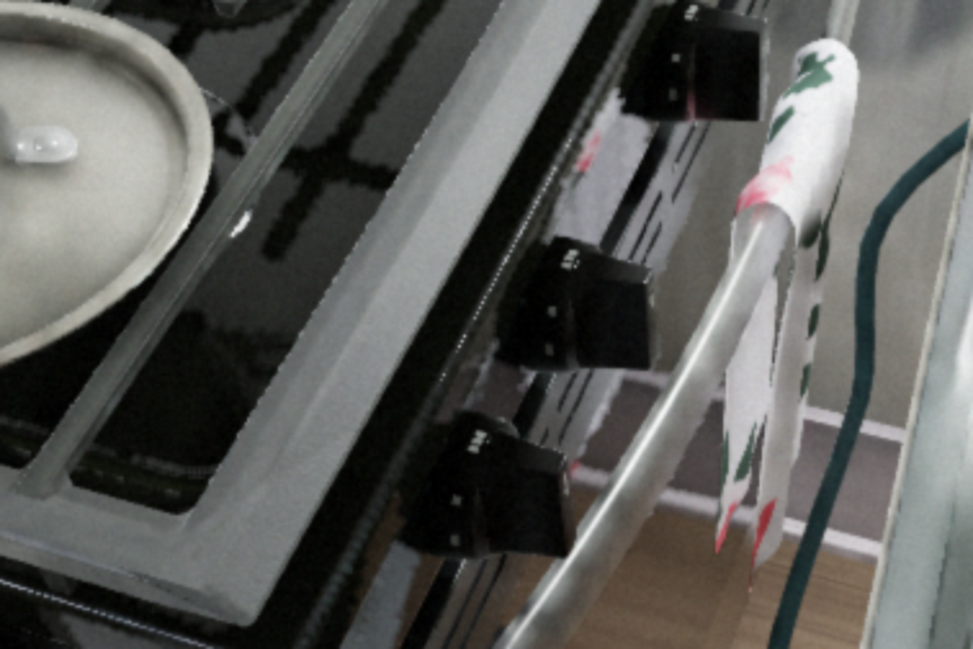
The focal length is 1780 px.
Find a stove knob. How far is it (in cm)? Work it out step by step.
Pixel: (516, 498)
Edge pixels: (498, 417), (498, 553)
Span in pixels = 553 - 417 = 136 px
Actual span: about 4.8 cm
Distance = focal length * actual span / span in pixels = 1780 * 4.8 / 136 = 62.8 cm
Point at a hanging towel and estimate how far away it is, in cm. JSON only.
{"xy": [827, 104], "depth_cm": 79.8}
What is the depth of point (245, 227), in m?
0.660
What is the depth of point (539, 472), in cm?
58.4
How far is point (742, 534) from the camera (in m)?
1.362
